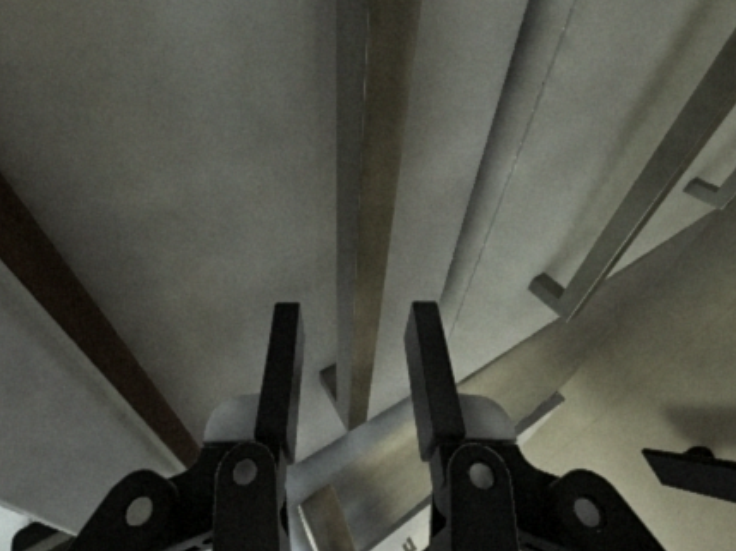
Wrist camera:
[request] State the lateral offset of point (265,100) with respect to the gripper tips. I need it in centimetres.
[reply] Left: 2.4 cm
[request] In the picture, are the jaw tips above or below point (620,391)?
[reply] Above
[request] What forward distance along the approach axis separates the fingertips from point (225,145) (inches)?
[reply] Approx. 0.9 in
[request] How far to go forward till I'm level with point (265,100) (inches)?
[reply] Approx. 1.2 in
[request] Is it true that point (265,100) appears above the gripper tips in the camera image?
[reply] Yes
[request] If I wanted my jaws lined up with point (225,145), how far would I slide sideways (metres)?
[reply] Left: 0.036 m
